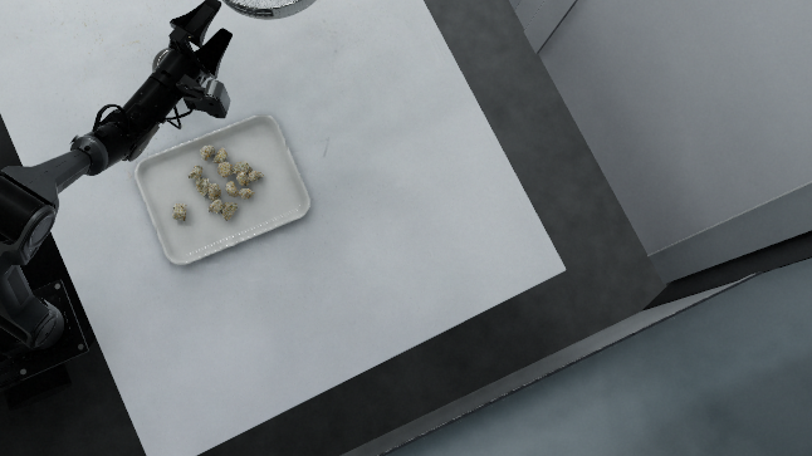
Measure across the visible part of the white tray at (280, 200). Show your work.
Real size ≈ 25.5 cm
Edges: (150, 217), (293, 160)
Size in pixels = √((293 − 150)² + (217 − 160)²) = 154 px
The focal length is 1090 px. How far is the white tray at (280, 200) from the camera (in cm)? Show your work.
Depth = focal length × real size ÷ size in pixels = 1090 × 25.5 ÷ 154 = 180.5 cm
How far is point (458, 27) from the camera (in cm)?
277.1
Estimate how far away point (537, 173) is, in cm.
268.4
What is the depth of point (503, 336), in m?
2.57
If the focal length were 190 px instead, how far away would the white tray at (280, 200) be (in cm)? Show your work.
Depth = focal length × real size ÷ size in pixels = 190 × 25.5 ÷ 154 = 31.5 cm
